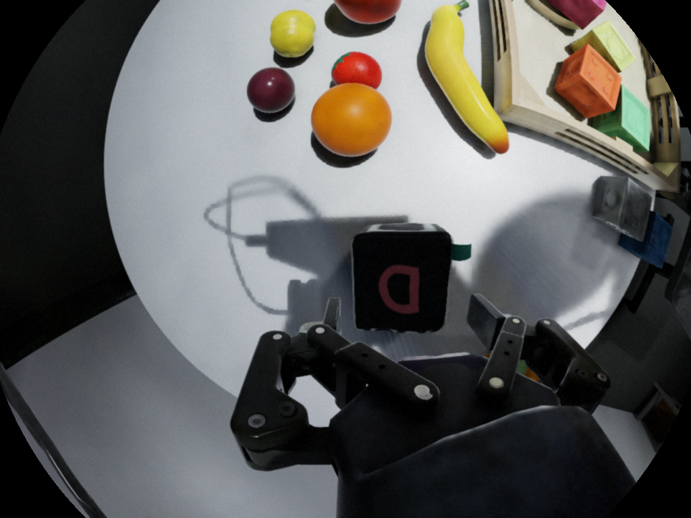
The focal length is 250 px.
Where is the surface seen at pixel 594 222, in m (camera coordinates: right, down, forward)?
(0.291, -0.043, 0.190)

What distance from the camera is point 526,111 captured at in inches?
5.97

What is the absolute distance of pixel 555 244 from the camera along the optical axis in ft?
0.698

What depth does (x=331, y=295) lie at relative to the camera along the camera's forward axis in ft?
0.958

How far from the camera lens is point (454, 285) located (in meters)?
0.255

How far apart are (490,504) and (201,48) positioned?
470 millimetres

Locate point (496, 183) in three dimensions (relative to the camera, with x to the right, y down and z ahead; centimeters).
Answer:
(15.2, -7.6, 21.5)

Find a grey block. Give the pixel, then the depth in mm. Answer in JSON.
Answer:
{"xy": [616, 194], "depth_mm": 147}

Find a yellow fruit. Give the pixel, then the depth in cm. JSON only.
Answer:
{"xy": [295, 22], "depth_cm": 16.9}

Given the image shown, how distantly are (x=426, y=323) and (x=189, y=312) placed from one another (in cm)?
37.9

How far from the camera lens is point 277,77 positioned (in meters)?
0.193

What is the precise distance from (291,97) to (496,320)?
0.261 meters

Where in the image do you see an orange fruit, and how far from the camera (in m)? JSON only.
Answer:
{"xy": [335, 115], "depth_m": 0.171}

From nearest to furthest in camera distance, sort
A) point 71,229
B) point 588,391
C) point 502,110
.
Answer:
point 588,391
point 502,110
point 71,229

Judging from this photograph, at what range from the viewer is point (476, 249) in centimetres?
23.9

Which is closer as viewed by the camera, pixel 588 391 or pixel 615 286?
pixel 588 391

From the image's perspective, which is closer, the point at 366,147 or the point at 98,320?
the point at 366,147

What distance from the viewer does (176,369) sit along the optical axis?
0.504 meters

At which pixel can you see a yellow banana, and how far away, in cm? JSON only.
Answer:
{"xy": [490, 128], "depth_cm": 17.4}

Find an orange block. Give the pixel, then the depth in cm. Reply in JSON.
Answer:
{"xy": [582, 101], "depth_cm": 14.0}

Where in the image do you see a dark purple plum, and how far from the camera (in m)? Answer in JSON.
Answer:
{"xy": [268, 84], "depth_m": 0.193}

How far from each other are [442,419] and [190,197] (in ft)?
1.221

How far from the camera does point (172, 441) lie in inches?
13.39
